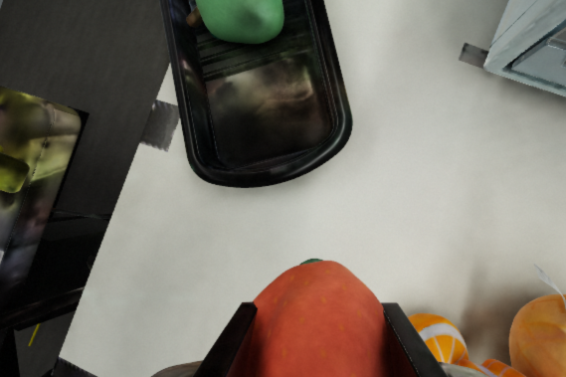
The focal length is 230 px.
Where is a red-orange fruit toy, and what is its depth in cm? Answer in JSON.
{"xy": [305, 334], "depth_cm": 6.0}
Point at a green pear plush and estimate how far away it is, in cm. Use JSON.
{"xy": [247, 4], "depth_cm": 20.1}
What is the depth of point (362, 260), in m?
0.22
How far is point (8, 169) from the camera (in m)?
0.19
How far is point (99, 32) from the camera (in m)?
1.15
